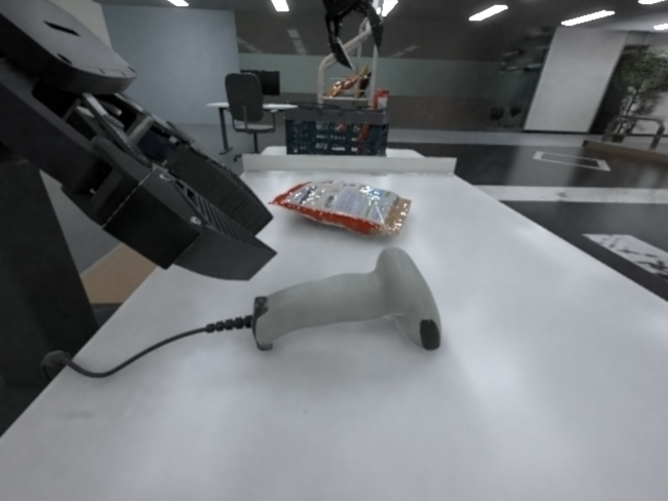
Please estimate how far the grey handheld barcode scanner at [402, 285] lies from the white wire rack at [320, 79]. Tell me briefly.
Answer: roughly 58.2 in
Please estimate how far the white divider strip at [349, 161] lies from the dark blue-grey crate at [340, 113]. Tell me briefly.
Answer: roughly 5.7 in
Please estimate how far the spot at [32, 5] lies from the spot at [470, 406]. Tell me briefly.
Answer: roughly 13.1 in
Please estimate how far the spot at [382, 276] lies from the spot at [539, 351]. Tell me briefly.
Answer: roughly 6.4 in
